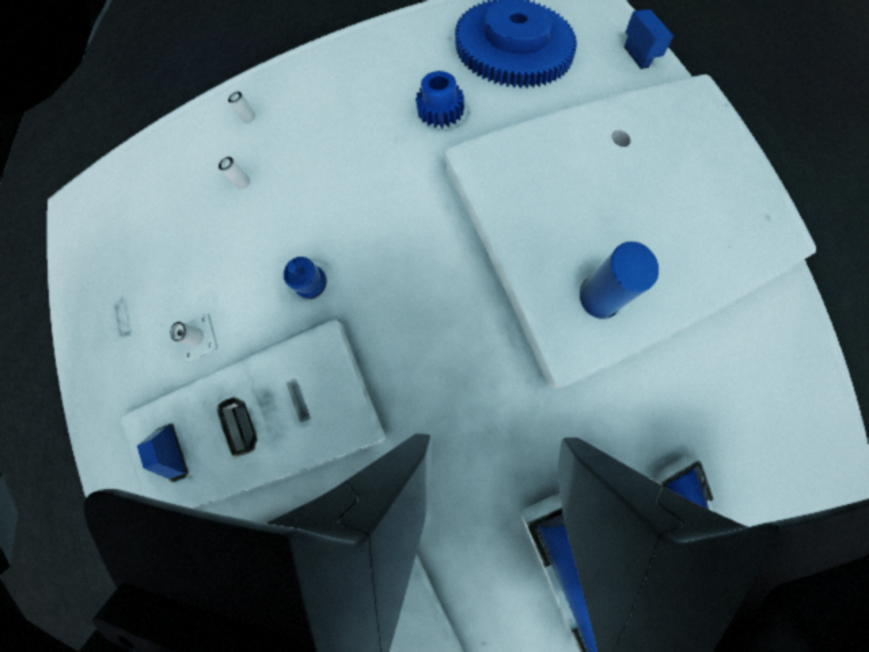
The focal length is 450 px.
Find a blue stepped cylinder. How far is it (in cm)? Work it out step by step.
Position in the image: (304, 285)
Edges: (294, 290), (316, 265)
Span in pixels = sqrt((316 - 294)^2 + (290 - 265)^2) = 33 px
Physical span ≈ 1.3 cm
Depth = focal length * physical span / span in pixels = 450 * 1.3 / 33 = 17.7 cm
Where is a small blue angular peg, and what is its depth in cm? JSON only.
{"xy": [163, 459], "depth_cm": 15.0}
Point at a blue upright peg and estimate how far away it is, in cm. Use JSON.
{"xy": [641, 270], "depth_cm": 12.3}
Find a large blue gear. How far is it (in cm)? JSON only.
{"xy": [507, 49], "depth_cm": 18.5}
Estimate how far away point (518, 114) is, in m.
0.191
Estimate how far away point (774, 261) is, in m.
0.156
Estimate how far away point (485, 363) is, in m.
0.171
